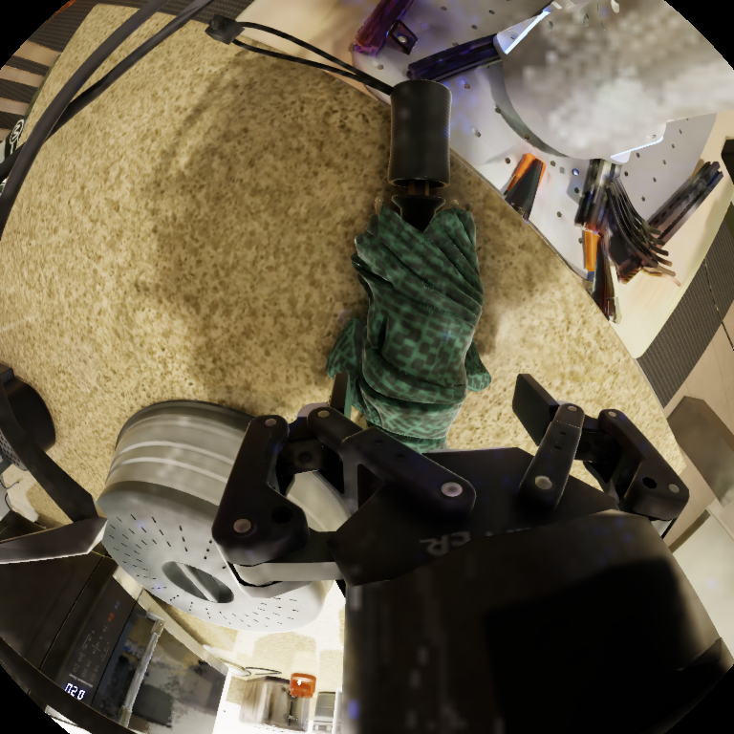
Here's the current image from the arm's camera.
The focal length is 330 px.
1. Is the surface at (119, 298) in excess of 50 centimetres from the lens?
no
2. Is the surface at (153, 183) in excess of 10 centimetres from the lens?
yes
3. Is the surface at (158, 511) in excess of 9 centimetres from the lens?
yes
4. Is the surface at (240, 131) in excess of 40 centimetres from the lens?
no
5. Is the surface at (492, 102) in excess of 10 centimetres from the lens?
yes
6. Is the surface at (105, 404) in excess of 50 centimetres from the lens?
no
